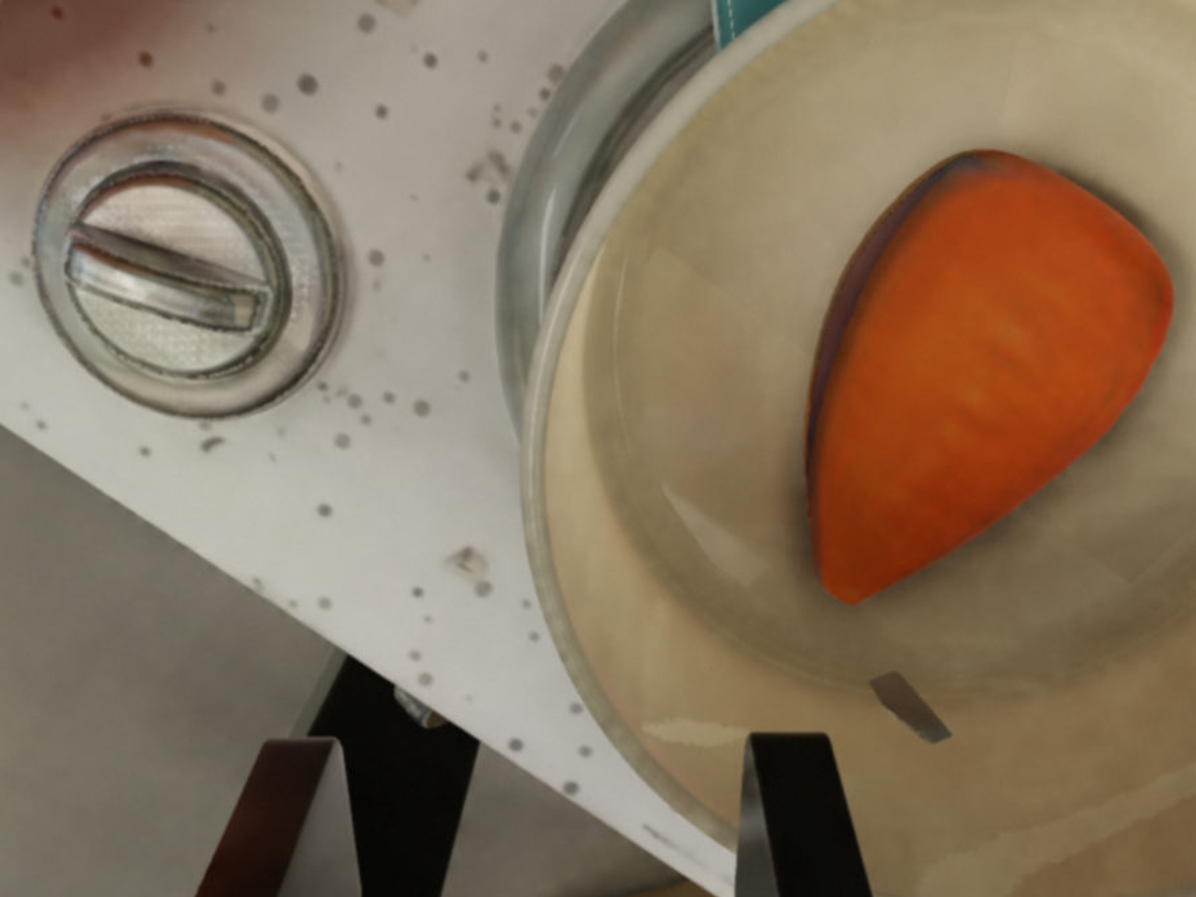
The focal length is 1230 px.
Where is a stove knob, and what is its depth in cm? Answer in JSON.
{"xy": [196, 268], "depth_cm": 20.0}
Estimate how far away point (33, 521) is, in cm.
85.8
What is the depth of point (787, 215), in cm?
18.6
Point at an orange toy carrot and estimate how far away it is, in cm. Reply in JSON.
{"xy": [990, 397], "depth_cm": 17.4}
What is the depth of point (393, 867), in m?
0.49
